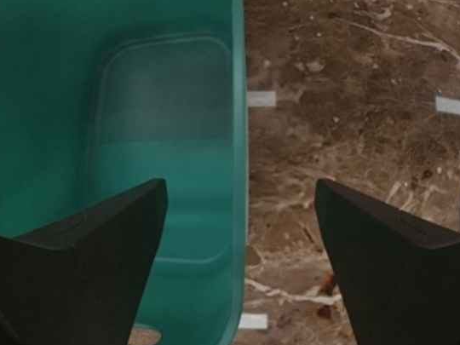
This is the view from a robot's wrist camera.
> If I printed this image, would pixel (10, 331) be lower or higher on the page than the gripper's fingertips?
lower
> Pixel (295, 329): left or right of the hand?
right
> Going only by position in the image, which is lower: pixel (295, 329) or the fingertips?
pixel (295, 329)
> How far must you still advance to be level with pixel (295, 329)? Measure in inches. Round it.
2
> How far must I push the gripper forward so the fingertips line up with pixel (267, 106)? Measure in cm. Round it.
15
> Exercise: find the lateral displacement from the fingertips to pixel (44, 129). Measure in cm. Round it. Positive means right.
-15
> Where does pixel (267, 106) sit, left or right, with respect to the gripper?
right
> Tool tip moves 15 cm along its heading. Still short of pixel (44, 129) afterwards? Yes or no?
no
